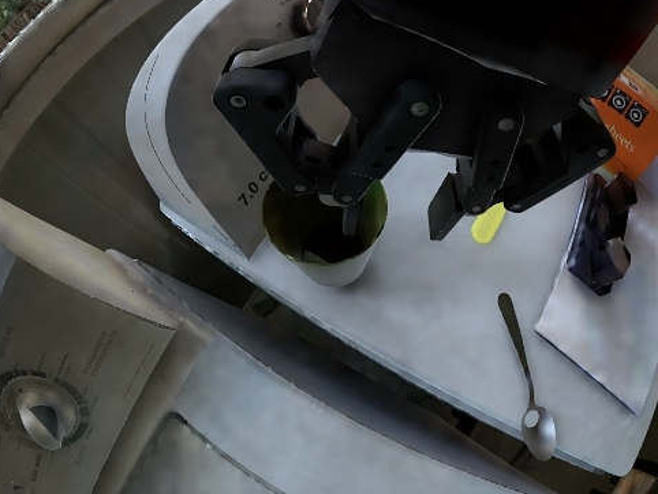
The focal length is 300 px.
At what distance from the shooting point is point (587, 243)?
230mm

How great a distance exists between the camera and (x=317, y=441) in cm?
21.5

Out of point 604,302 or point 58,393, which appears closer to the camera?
point 58,393

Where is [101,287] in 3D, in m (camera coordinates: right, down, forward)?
(-0.161, 0.028, 0.172)

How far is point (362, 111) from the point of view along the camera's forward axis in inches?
3.19

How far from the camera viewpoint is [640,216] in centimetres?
24.8

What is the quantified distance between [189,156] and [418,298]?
218 mm

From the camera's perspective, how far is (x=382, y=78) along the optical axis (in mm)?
68

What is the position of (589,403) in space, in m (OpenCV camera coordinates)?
(0.262, 0.153, 0.195)

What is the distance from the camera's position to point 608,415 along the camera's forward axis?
18.5 centimetres

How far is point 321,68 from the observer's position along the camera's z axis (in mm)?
68

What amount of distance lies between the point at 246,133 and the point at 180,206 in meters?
0.212

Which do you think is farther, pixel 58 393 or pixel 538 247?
pixel 538 247

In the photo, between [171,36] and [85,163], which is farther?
[85,163]

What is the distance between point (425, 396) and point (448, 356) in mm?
950

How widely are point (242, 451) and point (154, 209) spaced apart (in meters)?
0.492

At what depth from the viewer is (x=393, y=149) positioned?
8.5 centimetres
